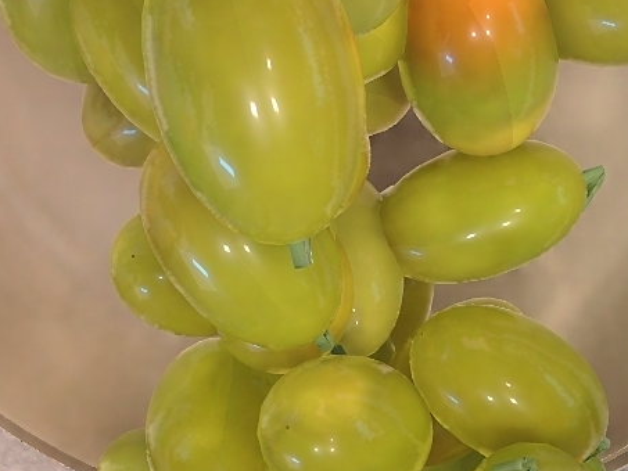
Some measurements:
- Is the surface at (75, 398) located more distant from the camera compared to the surface at (455, 427)? Yes or no?
= Yes.
- Is the surface at (538, 202) located more distant from the camera compared to the surface at (208, 286)? Yes or no?
= Yes.
- How far does the surface at (297, 305) lie from the point of view of this shot, in inches?
= 4.7
- Report the depth value at the surface at (373, 427). (in inches)
= 4.8
- What depth would a depth sensor at the camera report for the surface at (283, 302), in inches?
= 4.7
- What's the 3D distance the surface at (283, 302) to the surface at (373, 427), in inches?
= 0.8
